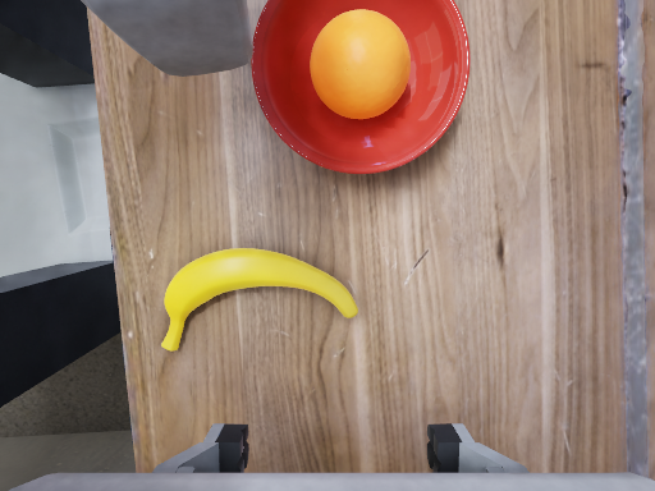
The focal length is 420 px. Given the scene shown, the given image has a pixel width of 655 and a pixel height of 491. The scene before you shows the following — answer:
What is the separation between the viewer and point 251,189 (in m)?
0.37

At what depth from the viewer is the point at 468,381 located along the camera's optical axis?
0.39 m

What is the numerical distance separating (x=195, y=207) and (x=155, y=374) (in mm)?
160

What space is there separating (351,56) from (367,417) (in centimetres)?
31.3

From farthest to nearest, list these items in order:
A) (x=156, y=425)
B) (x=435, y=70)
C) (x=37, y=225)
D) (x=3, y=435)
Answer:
(x=3, y=435) > (x=37, y=225) > (x=156, y=425) > (x=435, y=70)

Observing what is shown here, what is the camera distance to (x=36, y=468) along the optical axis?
3.660 feet

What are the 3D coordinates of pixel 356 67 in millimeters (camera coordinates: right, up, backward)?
(20, 124, -290)

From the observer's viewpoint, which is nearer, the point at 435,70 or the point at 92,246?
the point at 435,70

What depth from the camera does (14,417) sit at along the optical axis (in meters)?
1.28

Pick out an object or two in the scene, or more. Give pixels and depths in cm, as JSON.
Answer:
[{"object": "banana", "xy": [181, 301], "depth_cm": 35.2}, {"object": "orange", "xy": [367, 59], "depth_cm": 28.8}]

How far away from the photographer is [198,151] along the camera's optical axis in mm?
370

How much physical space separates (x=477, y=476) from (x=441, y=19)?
31.2 cm

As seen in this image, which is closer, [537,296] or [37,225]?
[537,296]

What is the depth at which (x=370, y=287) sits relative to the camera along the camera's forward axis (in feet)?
1.26

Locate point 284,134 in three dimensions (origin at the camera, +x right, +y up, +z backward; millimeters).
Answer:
(-32, 84, -316)

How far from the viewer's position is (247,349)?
0.39 m

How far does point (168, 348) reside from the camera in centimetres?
37.2

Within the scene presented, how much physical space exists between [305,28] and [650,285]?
1.265 ft
